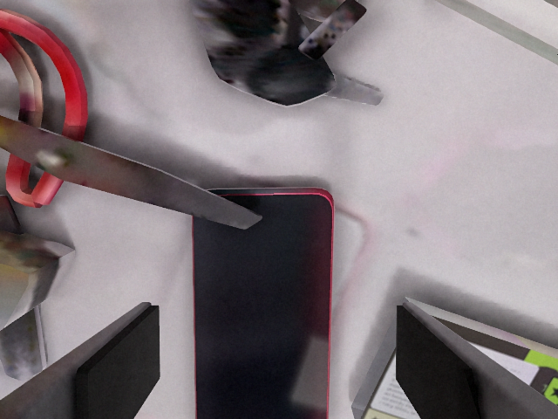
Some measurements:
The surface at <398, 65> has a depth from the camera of 7.7 in.
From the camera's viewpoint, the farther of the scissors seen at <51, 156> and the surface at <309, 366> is the surface at <309, 366>.
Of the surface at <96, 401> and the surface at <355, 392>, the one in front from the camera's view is the surface at <96, 401>.
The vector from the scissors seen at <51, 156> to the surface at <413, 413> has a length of 9.4 in.
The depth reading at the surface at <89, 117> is 7.9 in.
